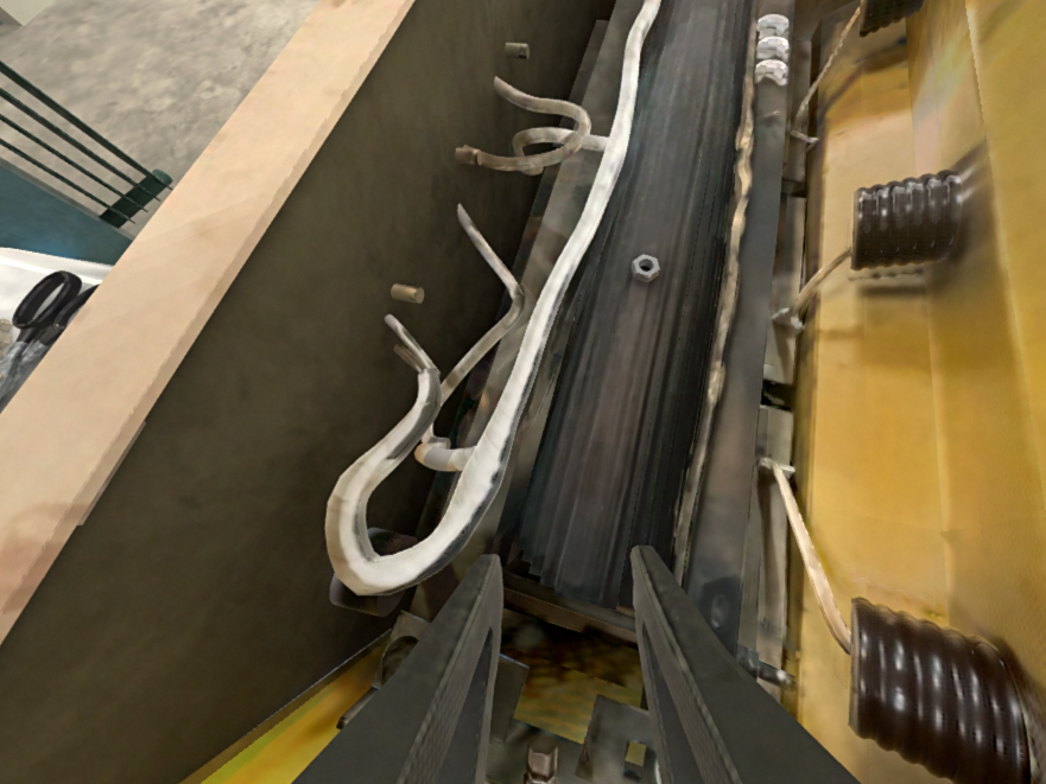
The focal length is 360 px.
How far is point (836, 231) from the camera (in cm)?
39.1
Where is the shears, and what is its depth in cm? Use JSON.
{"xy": [6, 368], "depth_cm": 39.7}
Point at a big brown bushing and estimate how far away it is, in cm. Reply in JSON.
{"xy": [912, 669], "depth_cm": 18.1}
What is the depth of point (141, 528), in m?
0.121
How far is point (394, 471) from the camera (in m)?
0.276
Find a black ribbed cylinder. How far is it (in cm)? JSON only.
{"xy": [581, 363], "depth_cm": 25.8}
